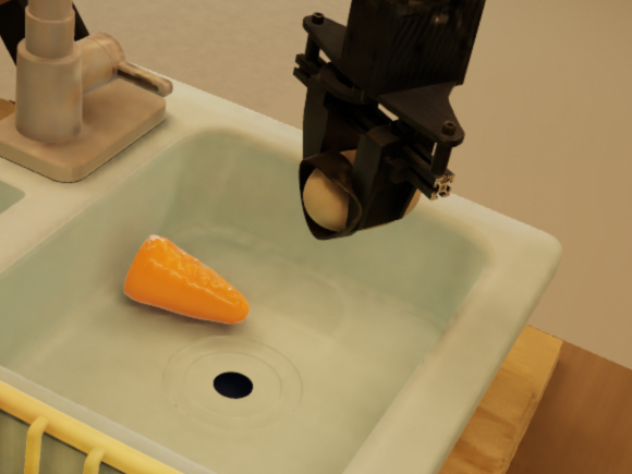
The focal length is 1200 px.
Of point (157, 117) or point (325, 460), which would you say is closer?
point (325, 460)

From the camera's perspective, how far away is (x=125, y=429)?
0.434 m

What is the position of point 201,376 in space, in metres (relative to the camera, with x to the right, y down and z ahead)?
(-0.053, 0.064, 0.550)

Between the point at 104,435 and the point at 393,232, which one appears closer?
the point at 104,435

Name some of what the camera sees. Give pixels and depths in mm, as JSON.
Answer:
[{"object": "orange toy carrot", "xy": [218, 300], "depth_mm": 563}, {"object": "grey toy faucet", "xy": [52, 53], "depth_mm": 537}, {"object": "yellow dish rack", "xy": [51, 421], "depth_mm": 423}]

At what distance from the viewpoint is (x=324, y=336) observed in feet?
1.912

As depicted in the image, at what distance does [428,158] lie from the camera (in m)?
0.468

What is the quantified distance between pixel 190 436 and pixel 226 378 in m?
0.067

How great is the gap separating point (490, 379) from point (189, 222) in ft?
0.673

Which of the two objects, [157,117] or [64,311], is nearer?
[64,311]

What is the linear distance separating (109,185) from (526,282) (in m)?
0.196

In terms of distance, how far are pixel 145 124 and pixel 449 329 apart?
0.614 feet

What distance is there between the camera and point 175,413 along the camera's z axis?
0.526 m

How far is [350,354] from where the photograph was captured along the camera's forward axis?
57.5cm

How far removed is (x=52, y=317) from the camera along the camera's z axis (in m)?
0.547

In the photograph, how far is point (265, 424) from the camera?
1.741 feet

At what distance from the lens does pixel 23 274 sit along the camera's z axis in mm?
509

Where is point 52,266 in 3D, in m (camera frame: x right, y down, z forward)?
(-0.115, 0.013, 0.529)
